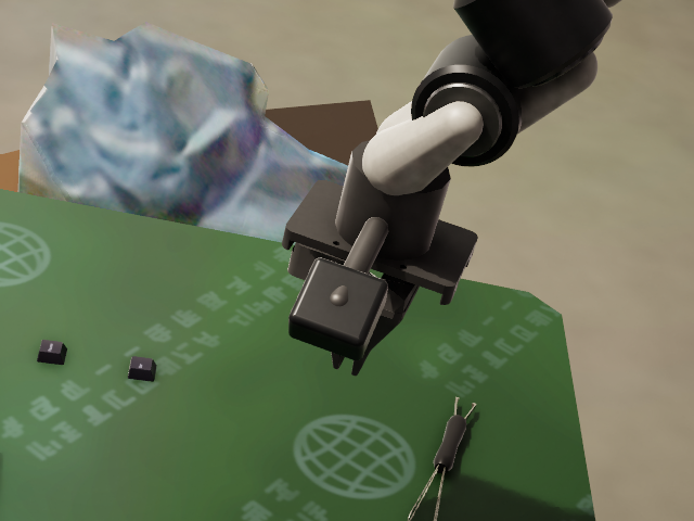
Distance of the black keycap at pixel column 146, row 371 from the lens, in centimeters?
99.6 cm
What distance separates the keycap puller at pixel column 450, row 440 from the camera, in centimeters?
98.8 cm
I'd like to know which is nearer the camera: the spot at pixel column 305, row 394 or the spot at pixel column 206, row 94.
the spot at pixel column 305, row 394
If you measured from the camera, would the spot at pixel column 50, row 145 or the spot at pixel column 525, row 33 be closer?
the spot at pixel column 525, row 33
